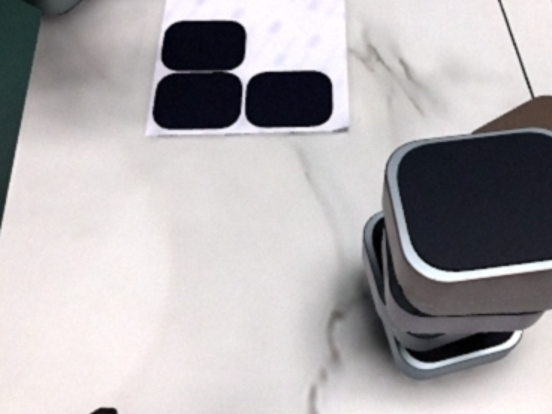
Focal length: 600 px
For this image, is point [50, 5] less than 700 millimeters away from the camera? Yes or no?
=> Yes.
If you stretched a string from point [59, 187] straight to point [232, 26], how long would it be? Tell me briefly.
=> approx 146 millimeters
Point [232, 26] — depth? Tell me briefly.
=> 385 millimeters from the camera.
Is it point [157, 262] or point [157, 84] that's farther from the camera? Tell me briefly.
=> Looks like point [157, 84].
